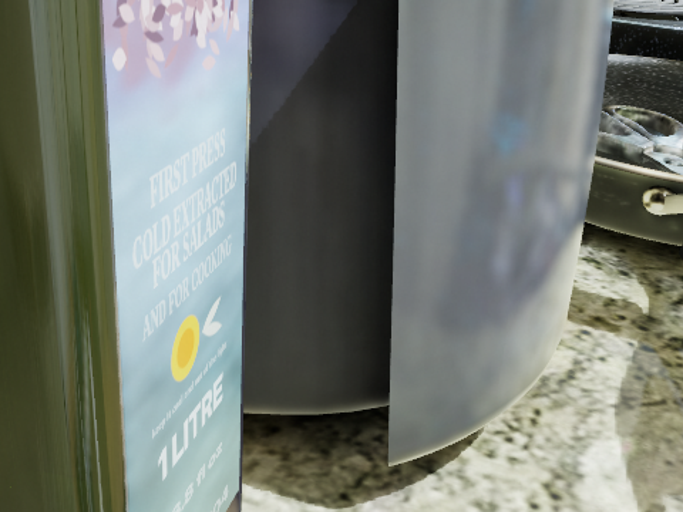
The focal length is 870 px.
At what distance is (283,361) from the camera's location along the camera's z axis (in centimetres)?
25.5

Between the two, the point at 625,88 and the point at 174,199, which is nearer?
the point at 174,199

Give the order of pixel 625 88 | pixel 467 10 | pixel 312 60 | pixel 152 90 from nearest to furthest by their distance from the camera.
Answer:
1. pixel 152 90
2. pixel 467 10
3. pixel 312 60
4. pixel 625 88

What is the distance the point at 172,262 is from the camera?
6.02 inches

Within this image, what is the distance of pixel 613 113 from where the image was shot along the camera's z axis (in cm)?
59.5

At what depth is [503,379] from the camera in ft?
0.809

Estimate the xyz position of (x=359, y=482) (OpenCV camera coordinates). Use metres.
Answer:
(0.005, 0.068, 0.259)

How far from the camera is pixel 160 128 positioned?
5.48 inches

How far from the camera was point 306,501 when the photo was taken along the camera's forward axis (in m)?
0.250

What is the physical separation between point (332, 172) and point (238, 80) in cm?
6.6

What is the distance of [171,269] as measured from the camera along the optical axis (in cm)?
15.3

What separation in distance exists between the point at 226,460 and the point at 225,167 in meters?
0.073

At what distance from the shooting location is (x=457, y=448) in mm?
276

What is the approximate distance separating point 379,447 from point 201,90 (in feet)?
0.513

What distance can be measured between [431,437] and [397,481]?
30 mm

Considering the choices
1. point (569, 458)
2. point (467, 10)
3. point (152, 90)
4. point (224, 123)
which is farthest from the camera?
point (569, 458)

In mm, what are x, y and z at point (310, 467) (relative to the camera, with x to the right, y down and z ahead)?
(-9, 64, 264)

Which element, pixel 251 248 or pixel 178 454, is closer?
pixel 178 454

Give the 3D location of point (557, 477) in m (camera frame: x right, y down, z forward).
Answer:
(0.067, 0.068, 0.267)

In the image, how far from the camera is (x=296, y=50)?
216 mm

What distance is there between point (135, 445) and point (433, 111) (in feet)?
0.326

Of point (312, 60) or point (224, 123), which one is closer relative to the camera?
point (224, 123)

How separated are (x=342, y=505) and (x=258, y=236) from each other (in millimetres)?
81
